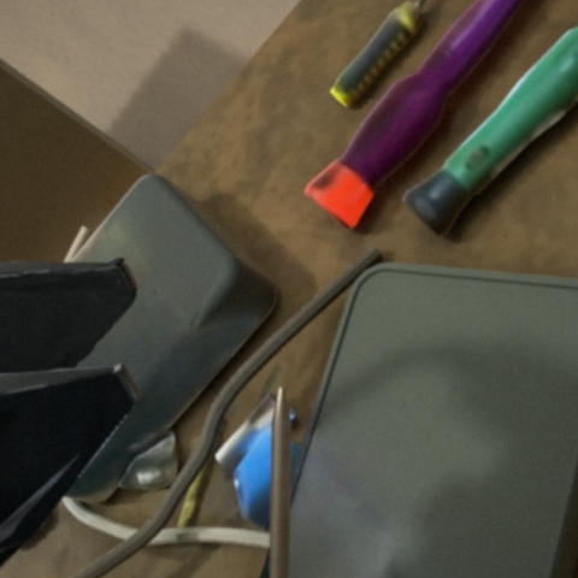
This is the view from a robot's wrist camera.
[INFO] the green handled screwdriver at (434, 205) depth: 10.0 inches
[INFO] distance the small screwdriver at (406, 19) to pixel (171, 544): 7.6 inches
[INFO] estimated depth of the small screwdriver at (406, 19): 11.7 inches
